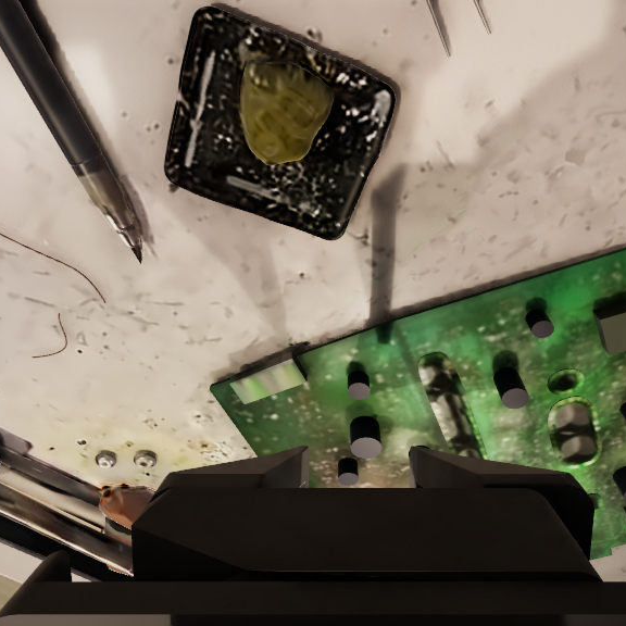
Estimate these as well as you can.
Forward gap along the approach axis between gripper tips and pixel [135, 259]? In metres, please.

Estimated 0.015 m.

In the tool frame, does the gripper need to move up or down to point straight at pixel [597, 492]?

It's down.

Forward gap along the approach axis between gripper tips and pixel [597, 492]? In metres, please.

Estimated 0.059 m.

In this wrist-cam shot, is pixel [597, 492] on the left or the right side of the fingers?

Right, judging by the image.

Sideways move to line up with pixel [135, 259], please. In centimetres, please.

7.4 cm left, approximately.

